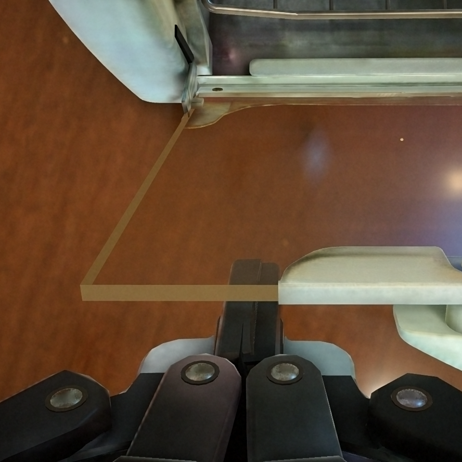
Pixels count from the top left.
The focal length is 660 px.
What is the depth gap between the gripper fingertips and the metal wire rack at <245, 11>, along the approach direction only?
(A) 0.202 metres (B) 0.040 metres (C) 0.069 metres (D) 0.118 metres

D

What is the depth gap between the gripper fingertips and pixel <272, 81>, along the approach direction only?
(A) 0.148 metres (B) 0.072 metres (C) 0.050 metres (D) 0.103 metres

A

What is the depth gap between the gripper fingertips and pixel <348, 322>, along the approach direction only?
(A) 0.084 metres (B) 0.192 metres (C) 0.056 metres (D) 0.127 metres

D

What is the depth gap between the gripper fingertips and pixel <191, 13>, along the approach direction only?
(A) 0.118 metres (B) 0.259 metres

A

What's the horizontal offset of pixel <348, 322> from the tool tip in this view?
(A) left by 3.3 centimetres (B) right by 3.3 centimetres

B

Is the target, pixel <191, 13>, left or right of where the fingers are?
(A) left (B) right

A

